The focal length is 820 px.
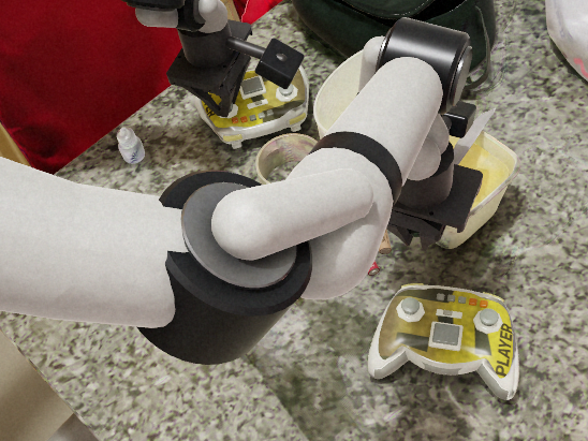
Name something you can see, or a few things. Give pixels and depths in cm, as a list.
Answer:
- game controller (435,322): 82.0 cm
- small bottle (130,153): 102.5 cm

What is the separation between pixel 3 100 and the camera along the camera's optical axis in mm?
1049

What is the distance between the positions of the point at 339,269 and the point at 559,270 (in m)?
0.51

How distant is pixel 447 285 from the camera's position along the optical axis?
35.15 inches

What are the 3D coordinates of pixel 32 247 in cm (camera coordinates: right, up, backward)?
(-11.6, -1.2, -36.4)

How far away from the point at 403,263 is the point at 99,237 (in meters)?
0.58

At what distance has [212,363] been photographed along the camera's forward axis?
0.43 m

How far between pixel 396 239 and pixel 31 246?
0.62m

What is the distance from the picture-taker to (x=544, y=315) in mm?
860

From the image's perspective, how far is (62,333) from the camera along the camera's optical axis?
0.92m

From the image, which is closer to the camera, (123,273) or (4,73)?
(123,273)

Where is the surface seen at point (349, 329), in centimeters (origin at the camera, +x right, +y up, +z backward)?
(5.9, -11.8, -87.7)

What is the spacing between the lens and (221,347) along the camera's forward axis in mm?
419

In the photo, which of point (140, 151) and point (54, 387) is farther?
point (140, 151)

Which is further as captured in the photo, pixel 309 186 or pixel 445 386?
pixel 445 386

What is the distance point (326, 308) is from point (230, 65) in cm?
29.1

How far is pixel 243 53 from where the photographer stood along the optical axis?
0.91 metres

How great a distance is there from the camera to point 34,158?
1119 millimetres
